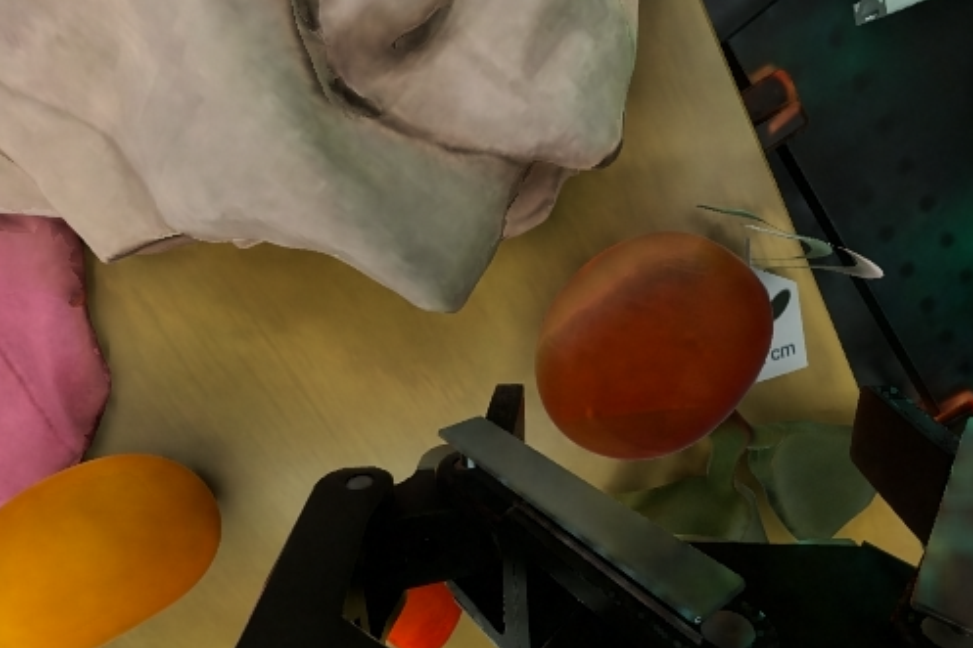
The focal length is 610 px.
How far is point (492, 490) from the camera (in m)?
0.104
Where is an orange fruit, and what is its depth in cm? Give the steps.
Location: (136, 529)
Endpoints: (42, 480), (129, 630)
Span in the image = √((129 − 42)² + (630 − 480)²) = 173 px
Physical span ≈ 5.7 cm
Depth = focal length × physical span / span in the image = 610 × 5.7 / 173 = 20.1 cm
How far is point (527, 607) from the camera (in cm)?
9.3
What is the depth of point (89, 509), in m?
0.194
